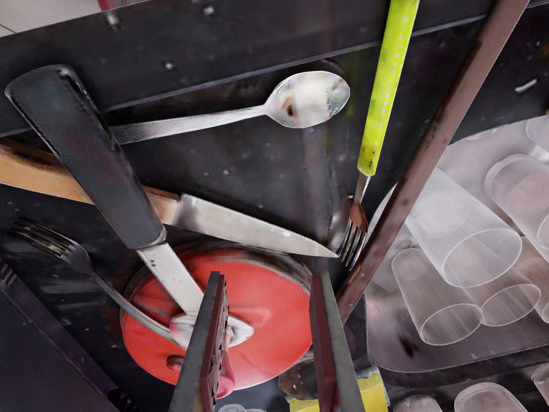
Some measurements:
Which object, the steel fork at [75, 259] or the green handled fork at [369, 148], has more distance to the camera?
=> steel fork
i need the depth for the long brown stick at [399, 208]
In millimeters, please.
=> 227
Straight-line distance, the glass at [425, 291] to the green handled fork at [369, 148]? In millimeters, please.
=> 250
